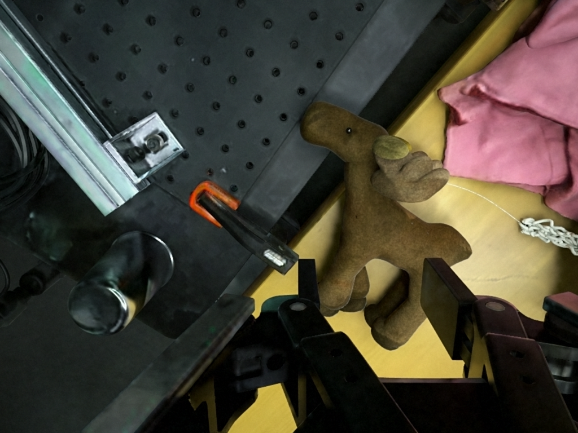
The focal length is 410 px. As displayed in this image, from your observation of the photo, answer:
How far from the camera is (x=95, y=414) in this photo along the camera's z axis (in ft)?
4.64

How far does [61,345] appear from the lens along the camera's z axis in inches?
52.42

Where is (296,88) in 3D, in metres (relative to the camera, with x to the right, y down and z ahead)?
(0.006, -0.105, 0.341)

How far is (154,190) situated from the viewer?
38.6 cm

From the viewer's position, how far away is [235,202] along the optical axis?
362 mm

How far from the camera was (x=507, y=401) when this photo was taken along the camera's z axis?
80 mm

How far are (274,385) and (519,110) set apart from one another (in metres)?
0.35

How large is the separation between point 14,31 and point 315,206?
0.90 metres

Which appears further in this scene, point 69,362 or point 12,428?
point 12,428

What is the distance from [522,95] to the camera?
0.974 feet

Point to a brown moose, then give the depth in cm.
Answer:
[389, 166], 30.8 cm

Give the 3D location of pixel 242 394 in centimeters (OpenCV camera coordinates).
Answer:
(-1.4, 5.2, 12.0)

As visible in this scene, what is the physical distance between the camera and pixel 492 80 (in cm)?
30.5

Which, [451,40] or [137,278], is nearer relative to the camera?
[137,278]

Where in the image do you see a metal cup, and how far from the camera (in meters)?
(122, 281), 0.327 meters

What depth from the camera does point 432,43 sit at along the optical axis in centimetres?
101.2

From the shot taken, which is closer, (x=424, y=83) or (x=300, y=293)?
(x=300, y=293)

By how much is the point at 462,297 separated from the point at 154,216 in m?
0.32
